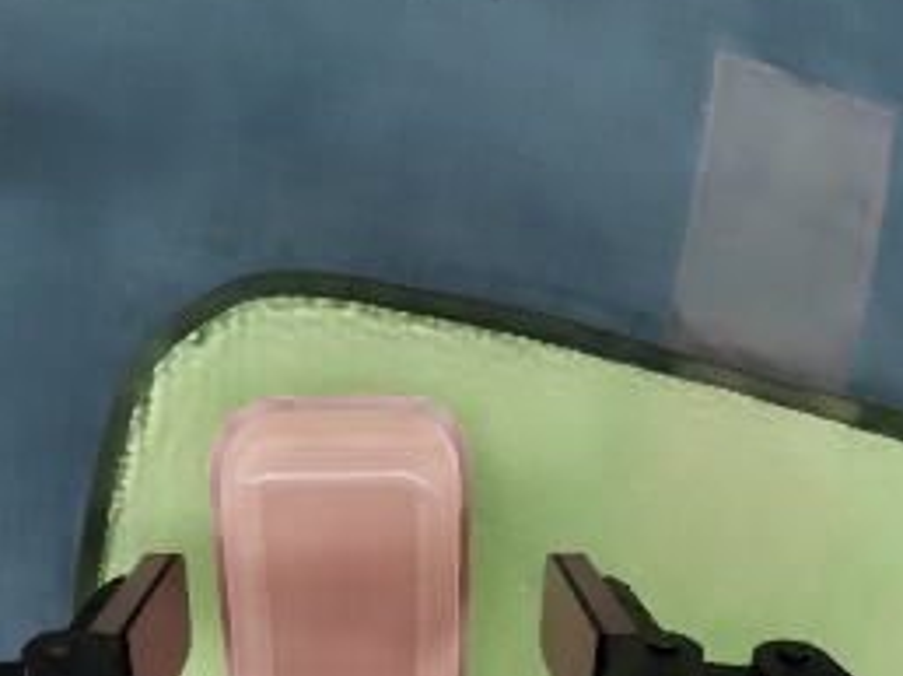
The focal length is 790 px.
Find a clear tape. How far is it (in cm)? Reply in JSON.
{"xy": [775, 211], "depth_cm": 16.0}
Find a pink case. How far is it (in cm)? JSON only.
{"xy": [386, 534], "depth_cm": 13.8}
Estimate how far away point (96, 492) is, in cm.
15.9
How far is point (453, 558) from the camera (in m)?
0.143
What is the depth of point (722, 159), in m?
0.158
